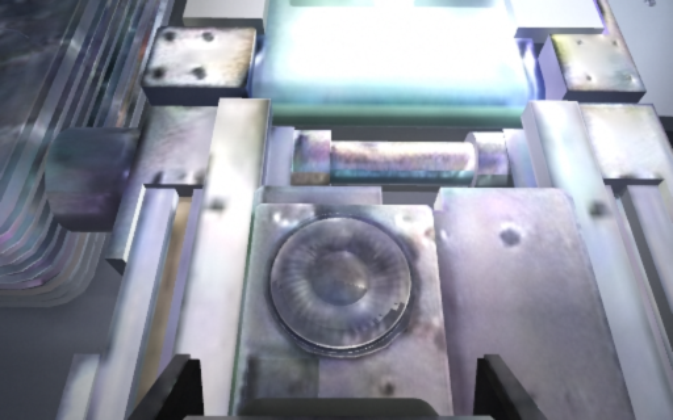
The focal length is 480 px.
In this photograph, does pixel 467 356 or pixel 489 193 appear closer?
pixel 467 356

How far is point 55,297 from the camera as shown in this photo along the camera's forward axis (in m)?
0.264

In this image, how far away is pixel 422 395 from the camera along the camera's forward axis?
13.7 cm

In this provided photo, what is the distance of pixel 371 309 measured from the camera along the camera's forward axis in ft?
0.482

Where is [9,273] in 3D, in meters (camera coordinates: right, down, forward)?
(-0.159, 0.031, 0.232)

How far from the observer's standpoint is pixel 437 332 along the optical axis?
146mm

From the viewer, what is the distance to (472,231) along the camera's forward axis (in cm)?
17.5

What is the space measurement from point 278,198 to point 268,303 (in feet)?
0.155

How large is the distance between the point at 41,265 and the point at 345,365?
7.29 inches

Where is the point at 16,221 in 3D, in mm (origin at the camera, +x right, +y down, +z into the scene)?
(-145, 5, 216)

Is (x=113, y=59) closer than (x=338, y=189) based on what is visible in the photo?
No

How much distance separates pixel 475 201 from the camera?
0.182 m

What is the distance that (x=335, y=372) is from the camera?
140 mm

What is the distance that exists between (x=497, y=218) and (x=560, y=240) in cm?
2.3

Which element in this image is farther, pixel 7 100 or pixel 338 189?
pixel 7 100

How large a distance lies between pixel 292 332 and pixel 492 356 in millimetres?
58

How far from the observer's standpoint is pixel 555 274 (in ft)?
0.546
